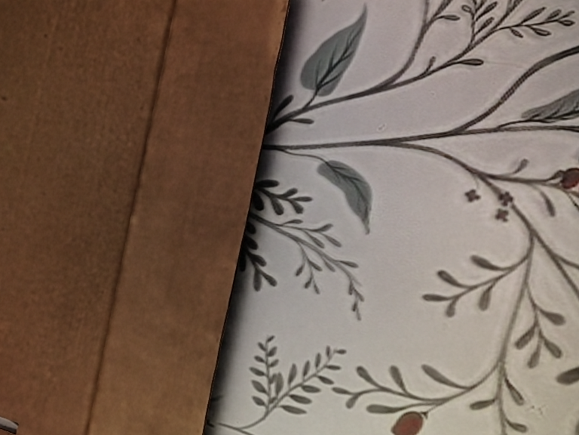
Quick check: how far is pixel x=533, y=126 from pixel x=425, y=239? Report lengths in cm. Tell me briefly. They're about 4.7 centimeters apart.
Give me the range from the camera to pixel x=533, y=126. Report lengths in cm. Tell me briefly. I'd estimate 21.9 centimeters.
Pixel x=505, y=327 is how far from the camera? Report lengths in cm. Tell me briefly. About 21.6 centimeters from the camera.
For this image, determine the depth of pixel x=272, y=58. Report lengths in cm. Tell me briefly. About 23.5 centimeters from the camera.
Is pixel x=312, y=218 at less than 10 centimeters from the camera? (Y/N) N
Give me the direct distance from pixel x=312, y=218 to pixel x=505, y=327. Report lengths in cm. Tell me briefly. That's roughly 7.0 centimeters.
